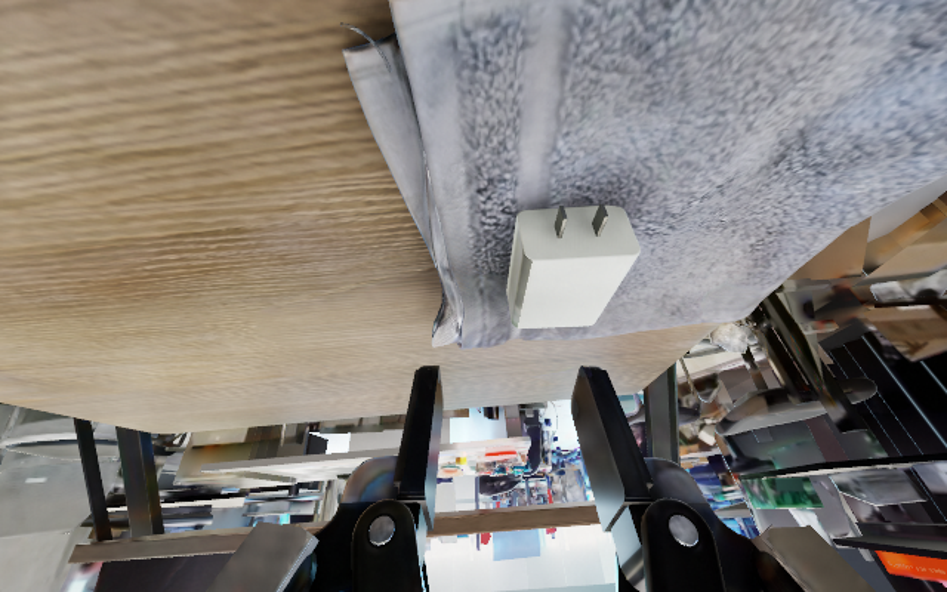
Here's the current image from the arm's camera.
To bring the tool in line with the white charger at (565,253), nudge it right.
Pixel (127,71) lies to the gripper's left.
The lateral shift required before the jaws line up with pixel (903,73) is 10 cm to the right.
The forward distance from the fingertips along the gripper's axis to the white charger at (565,253) is 2 cm.
